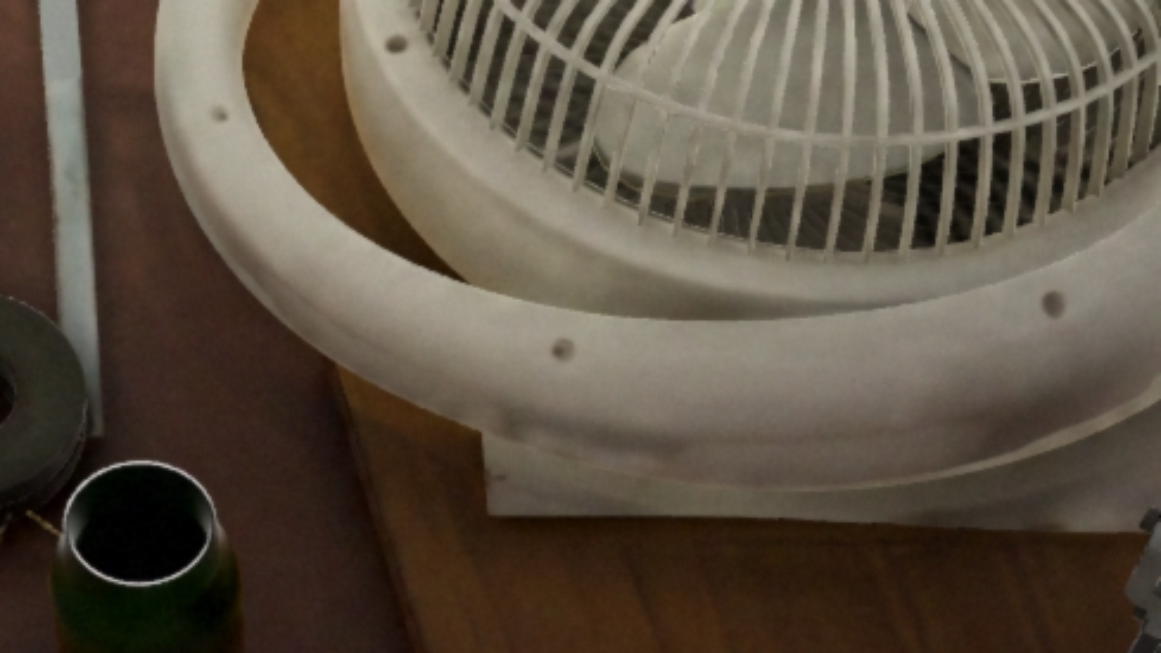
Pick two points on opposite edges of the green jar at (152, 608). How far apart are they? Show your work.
Real span ≈ 4.6 cm
Edge pixels: (52, 615), (242, 602)
Apparent span = √((242 - 52)² + (615 - 602)²) = 190 px
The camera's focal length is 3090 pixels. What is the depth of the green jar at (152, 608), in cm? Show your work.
Depth = focal length × real span / apparent span = 3090 × 4.6 / 190 = 74.8 cm
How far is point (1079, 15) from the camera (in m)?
0.749
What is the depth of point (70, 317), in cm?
86.7
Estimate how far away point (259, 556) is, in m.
0.830
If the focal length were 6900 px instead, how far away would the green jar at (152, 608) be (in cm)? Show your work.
Depth = focal length × real span / apparent span = 6900 × 4.6 / 190 = 167.1 cm
